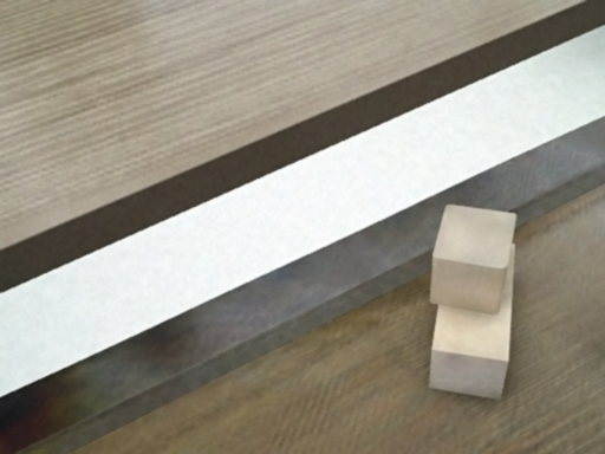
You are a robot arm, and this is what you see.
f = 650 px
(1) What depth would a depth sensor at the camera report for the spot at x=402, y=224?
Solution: around 0.345 meters
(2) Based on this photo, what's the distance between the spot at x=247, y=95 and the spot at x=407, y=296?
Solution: around 0.146 meters
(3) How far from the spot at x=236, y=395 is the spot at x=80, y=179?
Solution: around 0.136 meters
